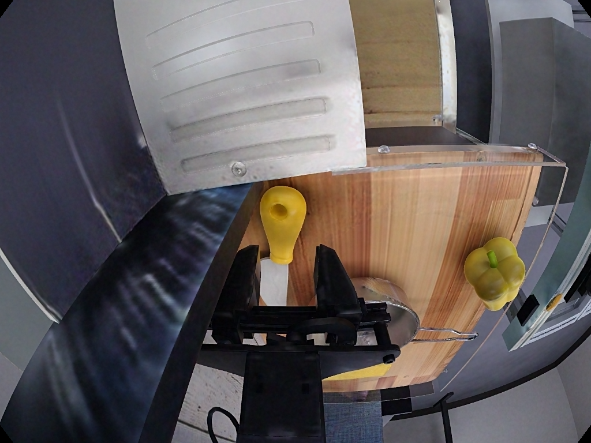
pixel x=260, y=385 vs the knife at x=284, y=225 nearer - pixel x=260, y=385
depth reading for the yellow bell pepper at x=496, y=262 - 133 mm
pixel x=408, y=140 vs pixel x=339, y=274 farther - pixel x=408, y=140
pixel x=299, y=387 or pixel x=367, y=329 nearer camera - pixel x=299, y=387
camera depth of pixel x=217, y=314 - 96 mm
pixel x=459, y=32 observed depth - 416 mm
